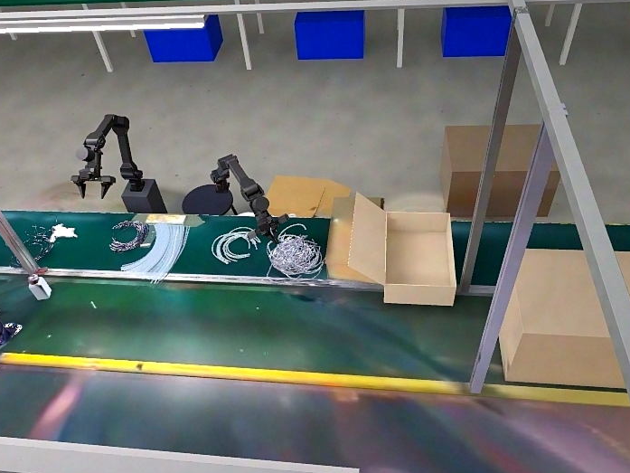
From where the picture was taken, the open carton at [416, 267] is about 231 centimeters away.
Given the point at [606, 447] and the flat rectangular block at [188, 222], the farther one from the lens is the flat rectangular block at [188, 222].
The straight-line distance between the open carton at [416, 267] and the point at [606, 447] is 92 centimeters.
